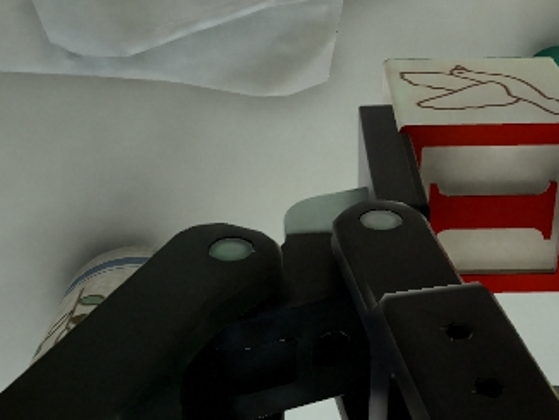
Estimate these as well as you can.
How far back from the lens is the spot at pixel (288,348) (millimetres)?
124 millimetres.
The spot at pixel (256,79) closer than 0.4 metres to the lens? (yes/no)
Yes.
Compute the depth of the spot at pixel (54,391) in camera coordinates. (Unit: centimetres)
9.6 centimetres.
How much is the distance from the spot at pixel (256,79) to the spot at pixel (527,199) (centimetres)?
19.2 centimetres.
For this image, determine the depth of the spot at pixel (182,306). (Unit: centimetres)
10.9 centimetres.
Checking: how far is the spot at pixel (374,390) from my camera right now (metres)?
0.109 metres.
